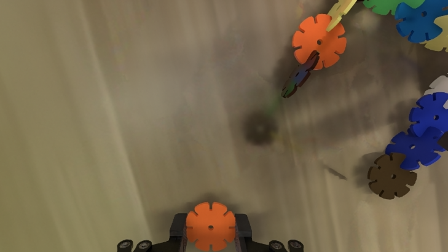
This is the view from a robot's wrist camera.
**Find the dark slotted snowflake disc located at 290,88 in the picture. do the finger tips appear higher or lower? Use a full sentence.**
The finger tips are lower in the picture.

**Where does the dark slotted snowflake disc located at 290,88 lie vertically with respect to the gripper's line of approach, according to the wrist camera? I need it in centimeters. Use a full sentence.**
According to the wrist camera, the dark slotted snowflake disc located at 290,88 sits relative to the claw's center line at 9 centimeters up.

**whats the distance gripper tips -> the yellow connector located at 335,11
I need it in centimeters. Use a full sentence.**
The distance separating the yellow connector located at 335,11 from the fingertips is 16 centimeters.

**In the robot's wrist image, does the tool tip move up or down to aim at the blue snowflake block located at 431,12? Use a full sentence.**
For pointing at the blue snowflake block located at 431,12, the required shift in the wrist image is up.

